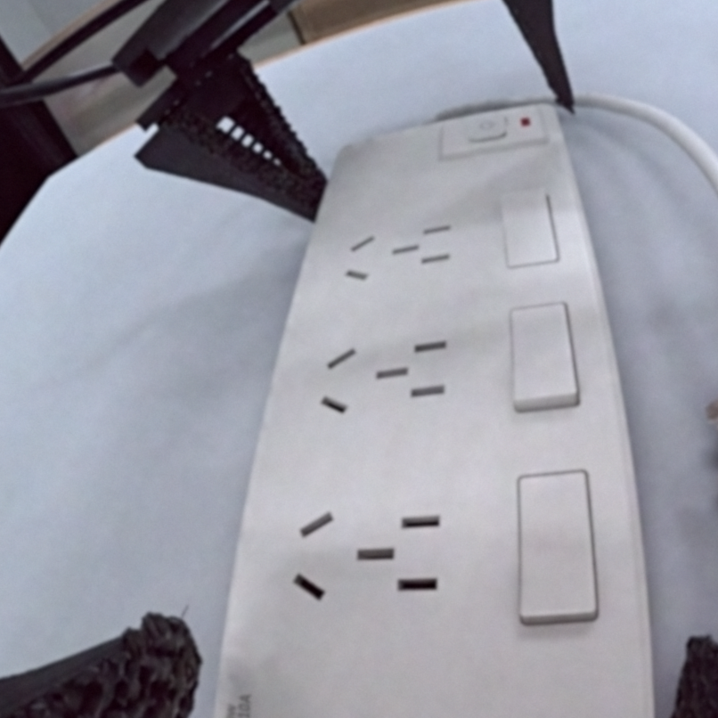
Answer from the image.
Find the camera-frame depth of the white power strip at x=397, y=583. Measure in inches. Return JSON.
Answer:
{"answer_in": 3.8}
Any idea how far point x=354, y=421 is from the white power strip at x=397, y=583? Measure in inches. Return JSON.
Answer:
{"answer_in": 1.6}
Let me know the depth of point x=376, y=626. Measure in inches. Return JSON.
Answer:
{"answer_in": 3.6}
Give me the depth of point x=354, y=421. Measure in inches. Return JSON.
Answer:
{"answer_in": 4.8}
